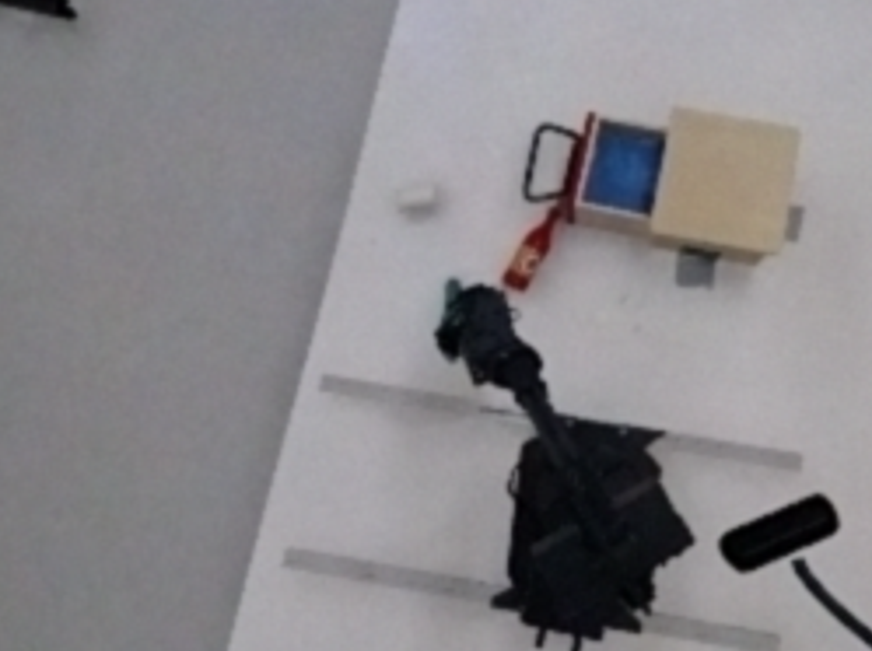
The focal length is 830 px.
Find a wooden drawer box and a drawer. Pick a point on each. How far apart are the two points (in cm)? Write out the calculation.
Wooden drawer box: at (726, 176), depth: about 93.4 cm
Drawer: at (576, 201), depth: about 95.1 cm
Difference across the image: about 17.1 cm
Depth difference = 95.1 - 93.4 = 1.7 cm
Straight-line distance = sqrt(difference across the image^2 + depth difference^2) = sqrt(17.1^2 + 1.7^2) = 17.2 cm
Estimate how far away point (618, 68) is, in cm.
106.8
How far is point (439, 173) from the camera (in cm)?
105.3
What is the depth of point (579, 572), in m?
0.575
